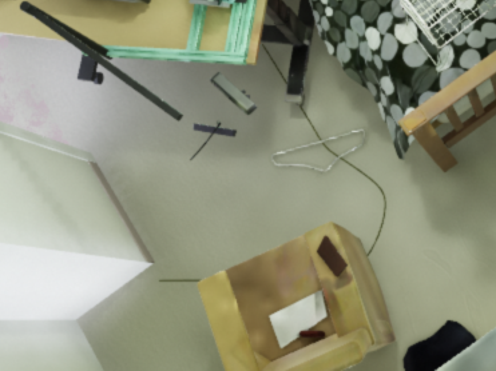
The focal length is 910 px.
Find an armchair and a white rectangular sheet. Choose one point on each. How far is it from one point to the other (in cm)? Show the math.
Armchair: pixel (284, 272), depth ≈ 357.7 cm
White rectangular sheet: pixel (305, 308), depth ≈ 352.0 cm
Gap in the image plane ≈ 15.7 cm
Depth gap = 357.7 − 352.0 = 5.7 cm
Distance = √(gap in the image plane² + depth gap²) = √(15.7² + 5.7²) = 16.7 cm
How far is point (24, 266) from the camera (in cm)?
333.5
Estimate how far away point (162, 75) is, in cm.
435.8
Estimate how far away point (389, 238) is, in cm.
396.3
